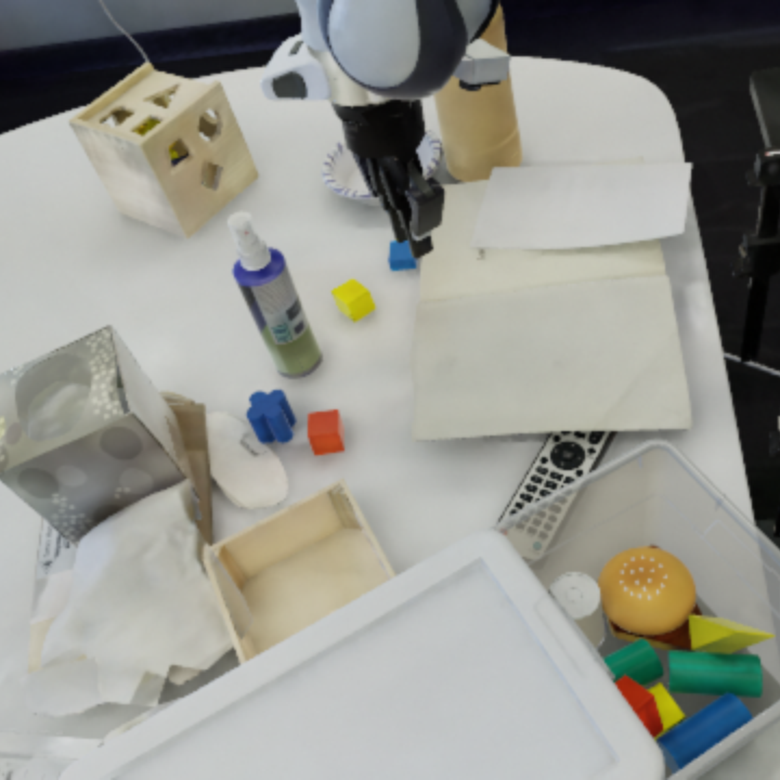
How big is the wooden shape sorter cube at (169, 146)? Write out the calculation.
Real span: about 19.9 cm
Opposite edges: (121, 81), (218, 211)
Span in the image = sqrt((218 - 121)^2 + (211 - 81)^2) = 162 px
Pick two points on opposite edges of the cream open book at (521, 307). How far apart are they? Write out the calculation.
Real span: about 24.7 cm
Opposite edges: (416, 312), (673, 301)
Span in the image = sqrt((673 - 416)^2 + (312 - 301)^2) = 257 px
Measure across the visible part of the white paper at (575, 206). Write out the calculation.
Real span: about 21.4 cm
Opposite edges: (481, 209), (686, 204)
Span in the image = sqrt((686 - 481)^2 + (209 - 204)^2) = 205 px
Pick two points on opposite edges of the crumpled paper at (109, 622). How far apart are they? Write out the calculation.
Real span: about 15.9 cm
Opposite edges: (41, 660), (220, 562)
Span in the image = sqrt((220 - 41)^2 + (660 - 562)^2) = 204 px
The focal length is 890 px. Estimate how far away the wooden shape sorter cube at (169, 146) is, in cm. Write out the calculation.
Distance from the camera = focal length * real span / span in the image = 890 * 19.9 / 162 = 109.3 cm
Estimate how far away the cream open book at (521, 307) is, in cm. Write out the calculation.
Distance from the camera = focal length * real span / span in the image = 890 * 24.7 / 257 = 85.5 cm
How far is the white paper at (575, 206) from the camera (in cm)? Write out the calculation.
Distance from the camera = focal length * real span / span in the image = 890 * 21.4 / 205 = 92.9 cm
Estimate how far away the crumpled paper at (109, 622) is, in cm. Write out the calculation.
Distance from the camera = focal length * real span / span in the image = 890 * 15.9 / 204 = 69.4 cm
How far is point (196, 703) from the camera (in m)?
0.580
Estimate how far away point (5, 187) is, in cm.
128.4
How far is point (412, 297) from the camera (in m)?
0.966
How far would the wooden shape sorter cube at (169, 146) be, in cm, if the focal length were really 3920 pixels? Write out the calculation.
Distance from the camera = focal length * real span / span in the image = 3920 * 19.9 / 162 = 481.5 cm
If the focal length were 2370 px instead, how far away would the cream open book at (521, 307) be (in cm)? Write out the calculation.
Distance from the camera = focal length * real span / span in the image = 2370 * 24.7 / 257 = 227.8 cm
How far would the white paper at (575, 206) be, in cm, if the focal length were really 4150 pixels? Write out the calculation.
Distance from the camera = focal length * real span / span in the image = 4150 * 21.4 / 205 = 433.2 cm
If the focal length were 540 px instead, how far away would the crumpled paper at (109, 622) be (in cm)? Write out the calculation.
Distance from the camera = focal length * real span / span in the image = 540 * 15.9 / 204 = 42.1 cm
